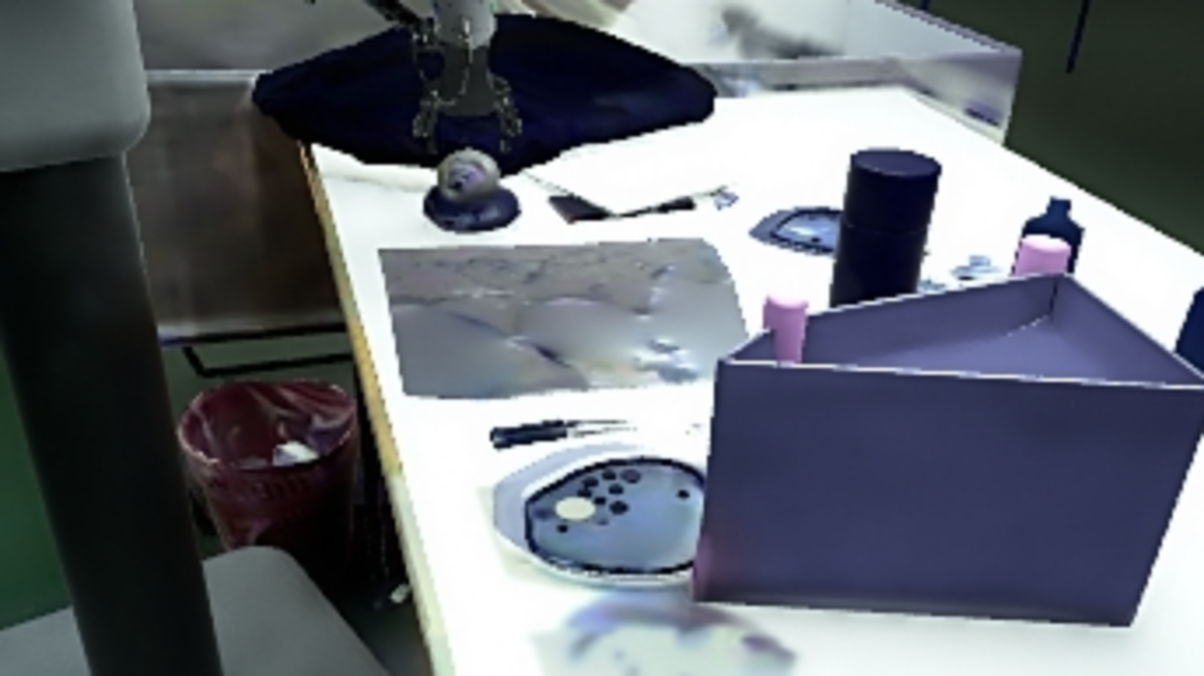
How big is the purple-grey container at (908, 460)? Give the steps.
Physical size ≈ 27.9 cm
Edges: (710, 410), (1200, 438)
Apparent size = √((1200 − 710)² + (438 − 410)²) = 491 px
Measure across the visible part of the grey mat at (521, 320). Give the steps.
Physical size ≈ 33.3 cm
Edges: (392, 326), (741, 312)
Apparent size = √((741 − 392)² + (326 − 312)²) = 349 px
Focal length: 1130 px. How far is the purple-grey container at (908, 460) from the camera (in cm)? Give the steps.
Depth = focal length × physical size ÷ apparent size = 1130 × 27.9 ÷ 491 = 64.2 cm
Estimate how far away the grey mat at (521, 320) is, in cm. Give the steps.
Depth = focal length × physical size ÷ apparent size = 1130 × 33.3 ÷ 349 = 107.8 cm
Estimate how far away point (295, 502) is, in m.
1.702
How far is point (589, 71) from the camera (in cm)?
159.6
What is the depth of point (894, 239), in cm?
81.7
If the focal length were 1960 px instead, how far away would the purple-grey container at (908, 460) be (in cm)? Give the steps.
Depth = focal length × physical size ÷ apparent size = 1960 × 27.9 ÷ 491 = 111.4 cm
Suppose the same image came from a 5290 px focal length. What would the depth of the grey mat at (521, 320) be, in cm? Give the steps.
Depth = focal length × physical size ÷ apparent size = 5290 × 33.3 ÷ 349 = 504.7 cm
